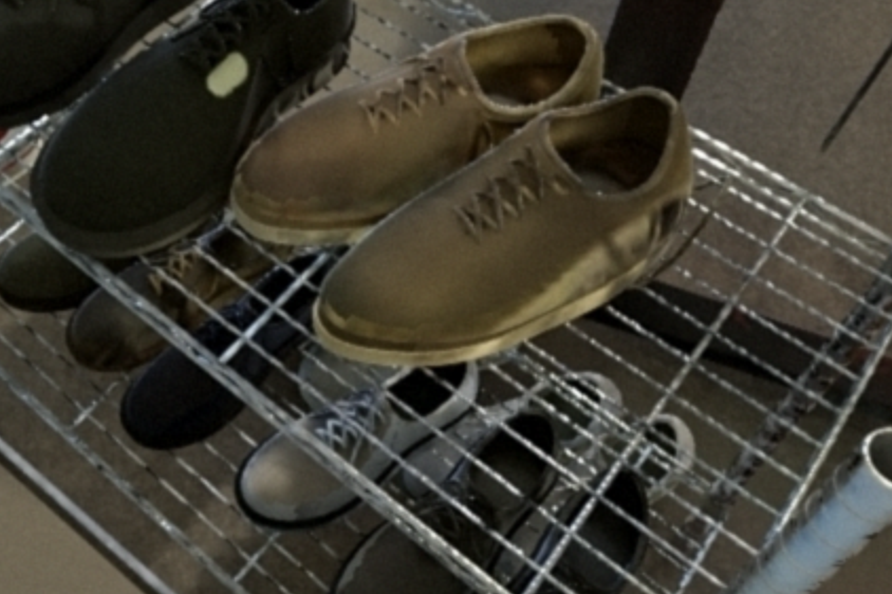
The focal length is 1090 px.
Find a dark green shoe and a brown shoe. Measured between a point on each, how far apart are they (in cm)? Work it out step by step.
Dark green shoe: at (153, 130), depth ~ 75.4 cm
Brown shoe: at (563, 210), depth ~ 69.3 cm
Gap across the image ~ 27.3 cm
Depth gap = 75.4 - 69.3 = 6.1 cm
Straight-line distance = sqrt(gap across the image**2 + depth gap**2) = sqrt(27.3**2 + 6.1**2) = 28.0 cm
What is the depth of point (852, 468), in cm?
35.9
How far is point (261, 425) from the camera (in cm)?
131.1
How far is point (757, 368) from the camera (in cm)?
130.6
